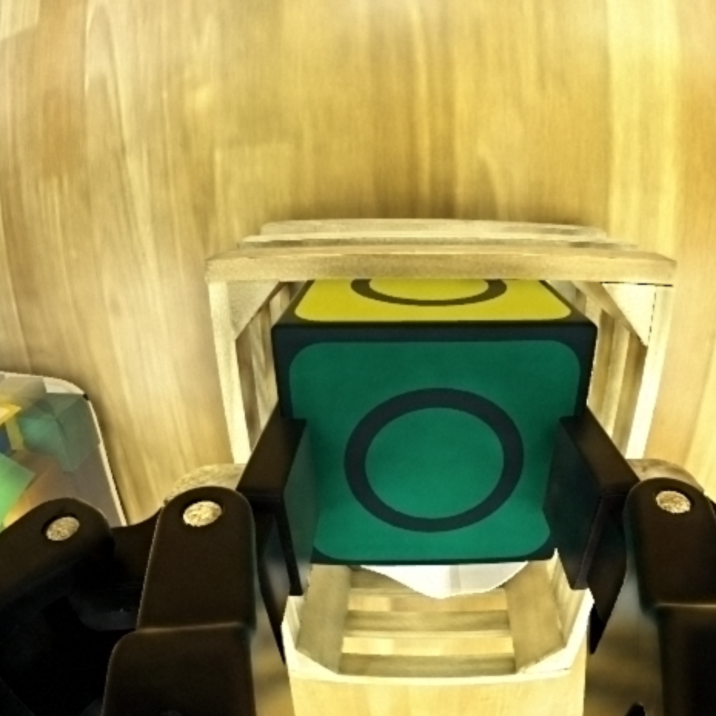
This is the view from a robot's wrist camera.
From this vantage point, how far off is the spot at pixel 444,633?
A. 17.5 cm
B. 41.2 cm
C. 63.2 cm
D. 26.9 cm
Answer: A. 17.5 cm
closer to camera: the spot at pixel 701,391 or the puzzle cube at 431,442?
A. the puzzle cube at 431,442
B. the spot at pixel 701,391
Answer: A. the puzzle cube at 431,442
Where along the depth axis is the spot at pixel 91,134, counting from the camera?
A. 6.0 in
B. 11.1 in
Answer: A. 6.0 in
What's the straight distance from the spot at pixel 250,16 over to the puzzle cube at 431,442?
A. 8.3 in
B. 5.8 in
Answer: B. 5.8 in
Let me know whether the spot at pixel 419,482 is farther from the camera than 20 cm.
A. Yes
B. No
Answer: B. No
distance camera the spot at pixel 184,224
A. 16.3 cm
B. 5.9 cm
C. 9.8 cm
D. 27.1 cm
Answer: A. 16.3 cm
